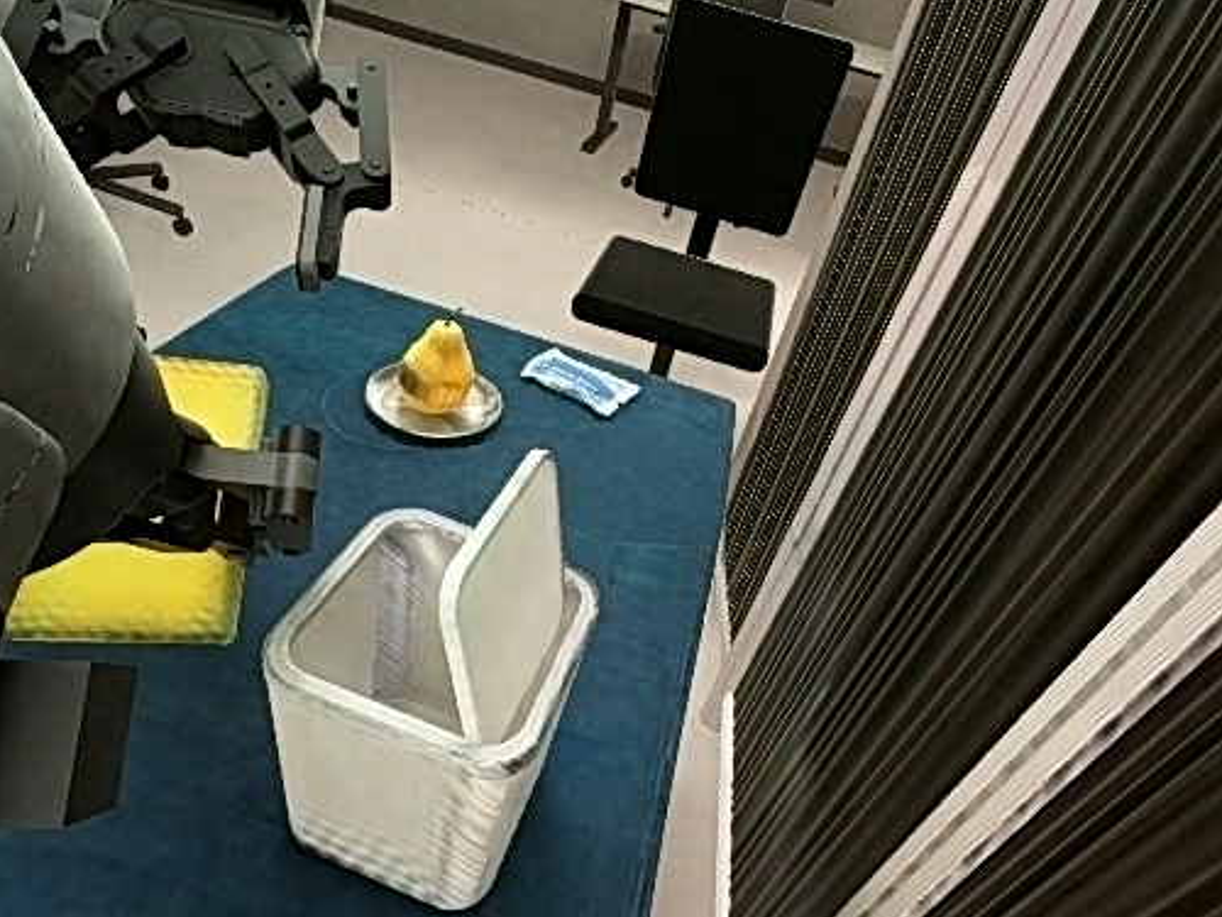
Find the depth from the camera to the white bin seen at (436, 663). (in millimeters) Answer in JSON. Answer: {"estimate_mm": 527}
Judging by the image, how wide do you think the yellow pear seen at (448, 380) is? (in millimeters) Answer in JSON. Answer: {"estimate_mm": 72}
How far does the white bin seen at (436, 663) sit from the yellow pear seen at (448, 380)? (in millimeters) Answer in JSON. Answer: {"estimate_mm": 334}
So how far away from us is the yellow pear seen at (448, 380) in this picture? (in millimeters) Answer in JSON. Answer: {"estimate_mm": 766}
